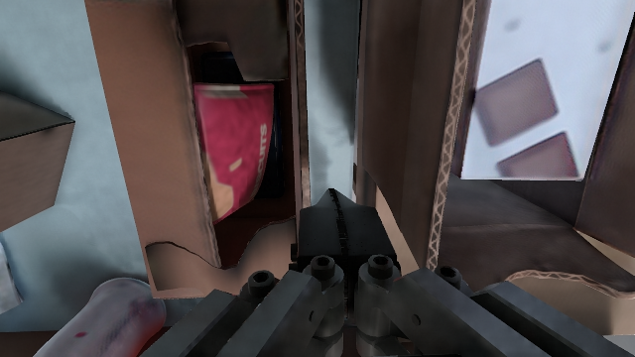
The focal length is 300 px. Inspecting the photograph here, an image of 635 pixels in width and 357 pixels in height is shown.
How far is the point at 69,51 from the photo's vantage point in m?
0.31

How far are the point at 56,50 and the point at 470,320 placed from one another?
16.52 inches

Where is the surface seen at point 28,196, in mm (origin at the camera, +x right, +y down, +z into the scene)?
(-299, 19, 308)

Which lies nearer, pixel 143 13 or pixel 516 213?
pixel 143 13

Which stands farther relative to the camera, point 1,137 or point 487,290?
point 1,137

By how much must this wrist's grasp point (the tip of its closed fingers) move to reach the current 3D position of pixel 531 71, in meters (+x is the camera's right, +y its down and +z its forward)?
(0.100, -0.059, 0.013)

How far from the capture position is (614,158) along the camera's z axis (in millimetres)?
156

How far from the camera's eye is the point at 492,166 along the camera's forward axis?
16.2 cm

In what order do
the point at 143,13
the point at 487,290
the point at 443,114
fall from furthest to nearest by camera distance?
1. the point at 143,13
2. the point at 443,114
3. the point at 487,290

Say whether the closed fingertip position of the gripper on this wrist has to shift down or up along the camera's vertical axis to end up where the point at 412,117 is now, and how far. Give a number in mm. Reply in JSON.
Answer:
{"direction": "up", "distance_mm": 38}

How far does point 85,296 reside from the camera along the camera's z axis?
39.6 cm

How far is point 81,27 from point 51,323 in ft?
1.28

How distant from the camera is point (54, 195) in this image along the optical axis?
0.35 meters

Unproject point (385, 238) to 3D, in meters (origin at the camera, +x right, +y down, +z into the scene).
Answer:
(0.018, 0.016, 0.079)

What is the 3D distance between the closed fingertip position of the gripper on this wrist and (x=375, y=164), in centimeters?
13.2

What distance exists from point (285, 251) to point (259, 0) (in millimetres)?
166

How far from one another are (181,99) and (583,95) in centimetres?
22.2

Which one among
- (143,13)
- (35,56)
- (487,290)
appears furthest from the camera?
(35,56)

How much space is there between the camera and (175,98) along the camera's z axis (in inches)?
7.17

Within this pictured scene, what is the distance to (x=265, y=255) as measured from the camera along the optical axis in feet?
0.73

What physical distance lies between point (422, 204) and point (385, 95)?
10.8 centimetres

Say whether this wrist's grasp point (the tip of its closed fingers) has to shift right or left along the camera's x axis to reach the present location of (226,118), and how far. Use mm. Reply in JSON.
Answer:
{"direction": "left", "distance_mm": 74}

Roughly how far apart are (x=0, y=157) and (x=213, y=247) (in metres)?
0.21

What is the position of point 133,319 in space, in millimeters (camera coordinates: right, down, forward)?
(-214, 164, 346)

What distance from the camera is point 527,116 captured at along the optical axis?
0.507 feet

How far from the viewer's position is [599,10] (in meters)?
0.14

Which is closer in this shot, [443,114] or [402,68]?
[443,114]
